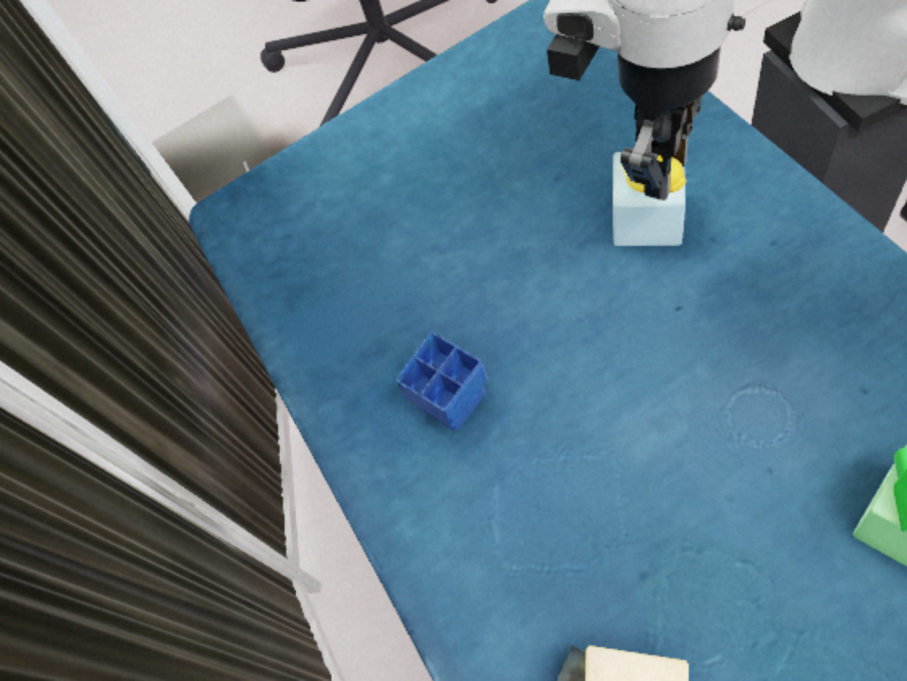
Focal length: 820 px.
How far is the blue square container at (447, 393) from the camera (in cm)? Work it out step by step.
True span ≈ 8.2 cm
Edge pixels: (412, 357), (476, 404)
Span in the image = √((476 − 412)² + (404 − 357)²) = 79 px
Distance = focal length × true span / span in the image = 820 × 8.2 / 79 = 85.1 cm
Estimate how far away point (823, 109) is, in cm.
90.5
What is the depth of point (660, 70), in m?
0.590
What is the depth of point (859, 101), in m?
0.875
